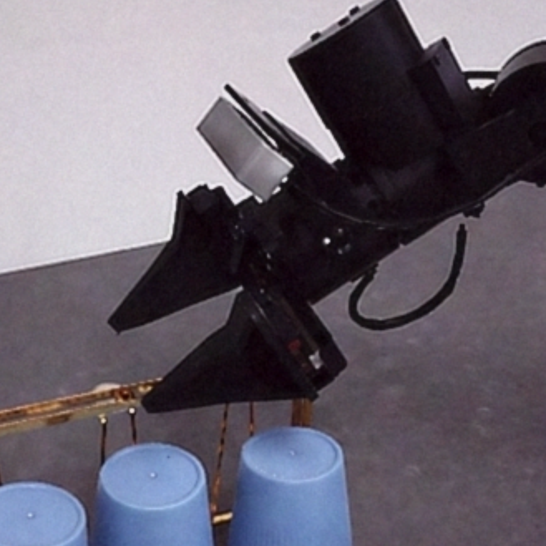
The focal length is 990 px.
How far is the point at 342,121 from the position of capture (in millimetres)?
503

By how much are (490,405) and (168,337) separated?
11.76 inches

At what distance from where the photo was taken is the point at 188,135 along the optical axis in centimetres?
105.7

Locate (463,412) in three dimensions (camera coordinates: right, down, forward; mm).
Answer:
(163, 119, 843)

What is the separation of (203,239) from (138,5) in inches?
18.81

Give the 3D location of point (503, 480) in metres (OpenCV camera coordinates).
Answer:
(0.180, 0.162, 0.766)

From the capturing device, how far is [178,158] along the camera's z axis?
1063 millimetres

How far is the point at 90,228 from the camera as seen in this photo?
1.046 metres

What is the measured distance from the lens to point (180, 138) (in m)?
1.054

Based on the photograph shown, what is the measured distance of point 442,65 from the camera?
1.627 feet

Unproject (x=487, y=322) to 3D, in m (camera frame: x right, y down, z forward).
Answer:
(0.210, 0.050, 0.978)

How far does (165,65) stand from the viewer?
1009 mm

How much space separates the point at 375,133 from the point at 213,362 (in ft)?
0.455

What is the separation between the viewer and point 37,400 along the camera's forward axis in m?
0.824

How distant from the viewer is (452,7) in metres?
1.157
